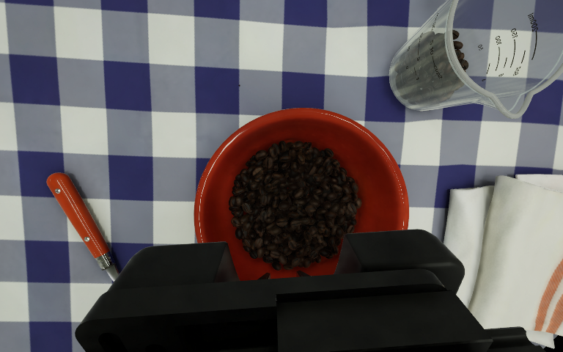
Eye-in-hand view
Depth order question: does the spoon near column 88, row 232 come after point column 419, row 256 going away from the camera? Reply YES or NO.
YES
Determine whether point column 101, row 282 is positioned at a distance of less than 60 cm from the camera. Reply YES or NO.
YES
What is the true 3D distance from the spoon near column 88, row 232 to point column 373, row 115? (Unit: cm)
around 29.2 cm
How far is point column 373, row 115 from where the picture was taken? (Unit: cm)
around 22.1 cm
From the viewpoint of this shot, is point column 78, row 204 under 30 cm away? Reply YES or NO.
YES
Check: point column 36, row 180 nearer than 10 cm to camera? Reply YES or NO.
NO
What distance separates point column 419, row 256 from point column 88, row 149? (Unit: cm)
around 27.4 cm
